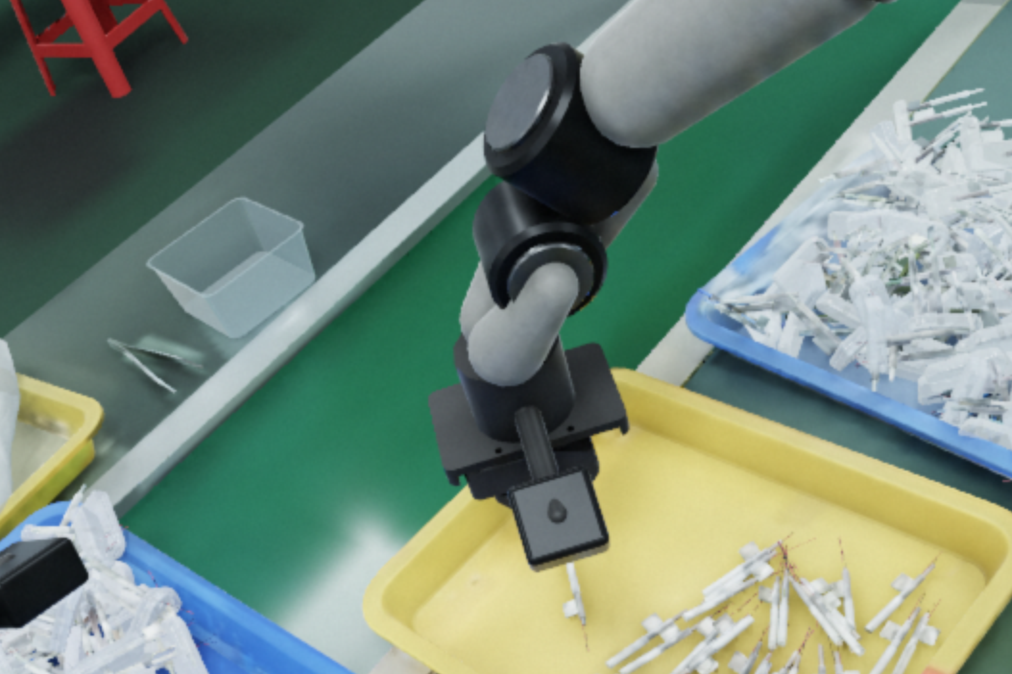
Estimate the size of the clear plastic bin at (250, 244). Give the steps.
Physical size: about 13.4 cm
Opposite edges: (182, 308), (296, 220)
Size in pixels = sqrt((296 - 182)^2 + (308 - 220)^2) = 144 px
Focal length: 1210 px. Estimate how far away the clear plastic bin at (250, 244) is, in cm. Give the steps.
Depth = focal length * physical size / size in pixels = 1210 * 13.4 / 144 = 112.6 cm
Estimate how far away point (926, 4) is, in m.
1.15
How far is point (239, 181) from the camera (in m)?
1.26
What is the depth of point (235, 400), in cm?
100.7
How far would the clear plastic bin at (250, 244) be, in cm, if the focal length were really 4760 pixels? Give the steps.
Depth = focal length * physical size / size in pixels = 4760 * 13.4 / 144 = 442.9 cm
